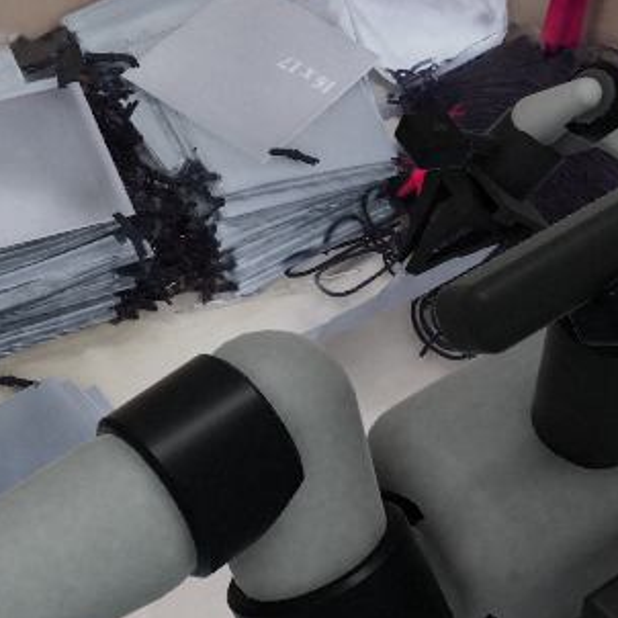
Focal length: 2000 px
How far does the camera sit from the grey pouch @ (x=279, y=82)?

around 1.7 m

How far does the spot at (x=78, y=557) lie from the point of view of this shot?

around 0.9 m

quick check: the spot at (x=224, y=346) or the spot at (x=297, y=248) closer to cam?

the spot at (x=224, y=346)

